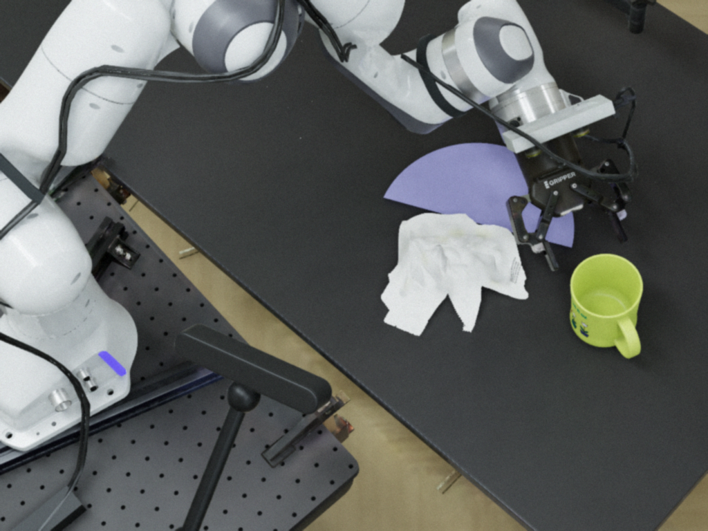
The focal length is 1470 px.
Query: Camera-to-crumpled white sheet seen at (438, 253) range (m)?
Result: ~1.89 meters.
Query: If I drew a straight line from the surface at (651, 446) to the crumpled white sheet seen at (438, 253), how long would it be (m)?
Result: ~0.36 meters.
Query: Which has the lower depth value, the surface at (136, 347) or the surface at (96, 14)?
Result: The surface at (96, 14).
